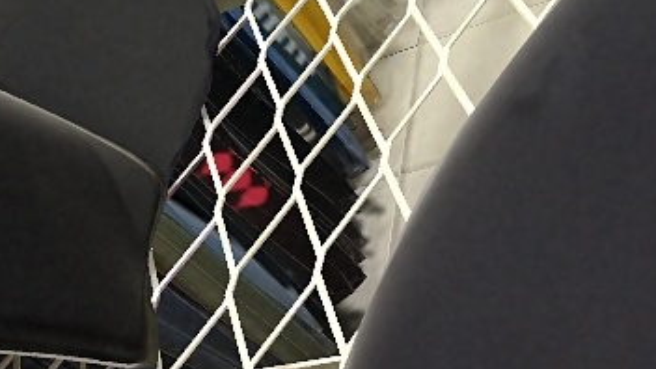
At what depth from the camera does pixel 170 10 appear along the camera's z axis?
314 mm

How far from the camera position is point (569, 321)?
0.199 feet

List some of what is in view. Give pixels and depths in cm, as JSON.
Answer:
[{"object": "black cap", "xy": [112, 38], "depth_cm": 31.1}]

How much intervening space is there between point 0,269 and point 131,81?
0.107m

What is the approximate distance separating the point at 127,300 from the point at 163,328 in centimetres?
97.8

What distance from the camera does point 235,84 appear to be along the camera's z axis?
1461mm

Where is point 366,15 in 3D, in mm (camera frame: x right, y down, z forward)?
(81, -345, 1972)

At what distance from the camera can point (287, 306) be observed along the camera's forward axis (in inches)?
57.13

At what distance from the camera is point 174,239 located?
1.284 m

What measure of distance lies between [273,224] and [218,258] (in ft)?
3.619

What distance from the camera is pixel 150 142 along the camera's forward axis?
279 millimetres

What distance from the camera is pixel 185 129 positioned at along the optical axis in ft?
0.912

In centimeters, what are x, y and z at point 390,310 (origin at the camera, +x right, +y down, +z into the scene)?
(0.5, 1.1, 7.9)

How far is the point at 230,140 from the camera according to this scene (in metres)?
1.414
